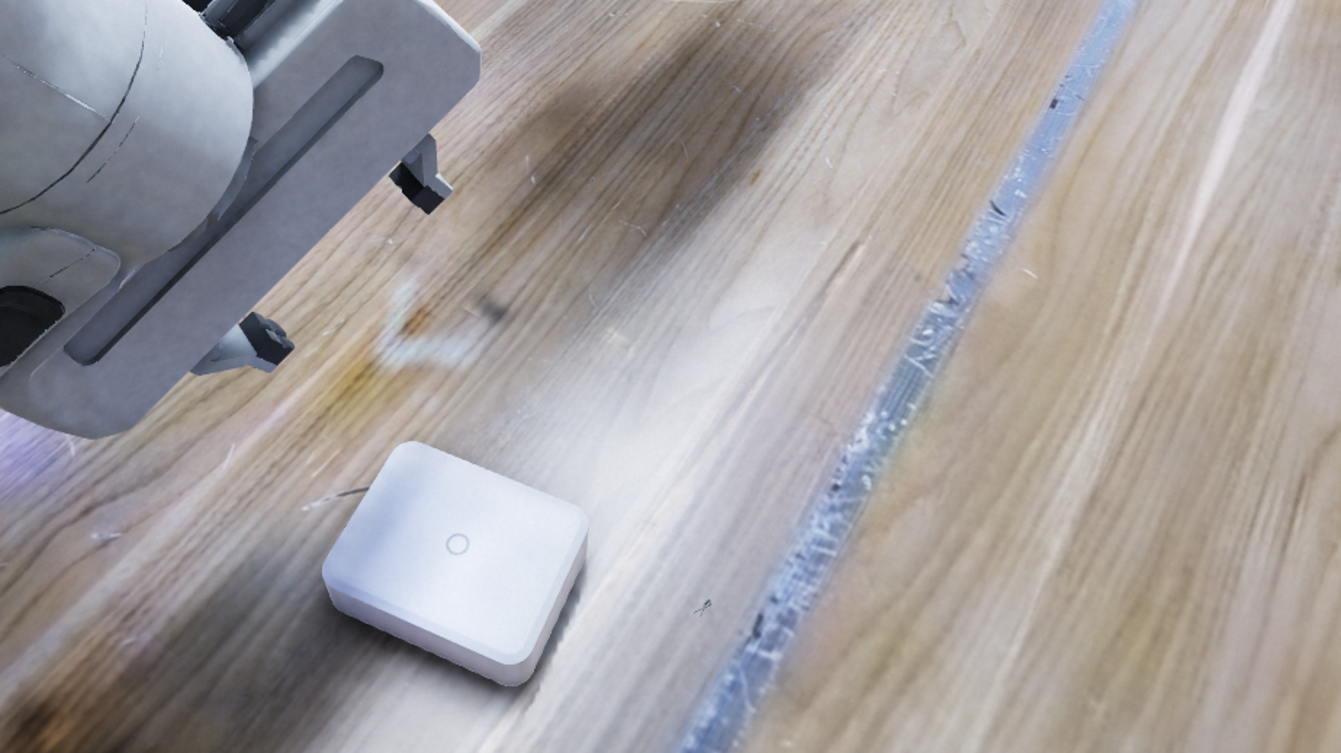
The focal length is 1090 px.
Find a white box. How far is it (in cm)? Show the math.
Pixel: (472, 563)
Edges: (355, 512), (562, 605)
Size in pixels = sqrt((562 - 355)^2 + (605 - 512)^2) = 227 px
Physical size: about 10.0 cm
Distance from the camera = focal length * physical size / size in pixels = 1090 * 10.0 / 227 = 48.0 cm
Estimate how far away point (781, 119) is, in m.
0.693
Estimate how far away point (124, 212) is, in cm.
30.3
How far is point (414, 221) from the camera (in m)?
0.626
